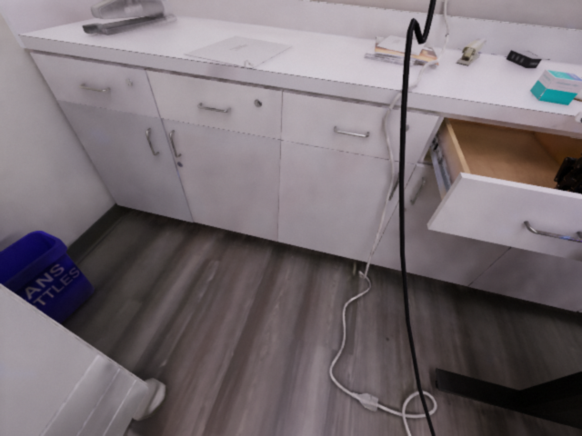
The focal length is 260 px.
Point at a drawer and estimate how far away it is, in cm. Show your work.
Position in the image: (185, 94)
Endpoints: (153, 94), (281, 114)
Span in the image = sqrt((281 - 153)**2 + (114 - 94)**2) = 130 px
Real span ~ 44.8 cm
Depth = focal length * real span / span in the image = 260 * 44.8 / 130 = 89.6 cm
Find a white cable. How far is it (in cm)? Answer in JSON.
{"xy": [373, 403], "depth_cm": 90.8}
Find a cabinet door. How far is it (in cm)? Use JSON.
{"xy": [115, 150], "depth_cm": 110.4}
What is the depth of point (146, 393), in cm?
87.2
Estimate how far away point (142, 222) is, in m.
1.455
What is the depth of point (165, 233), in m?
1.411
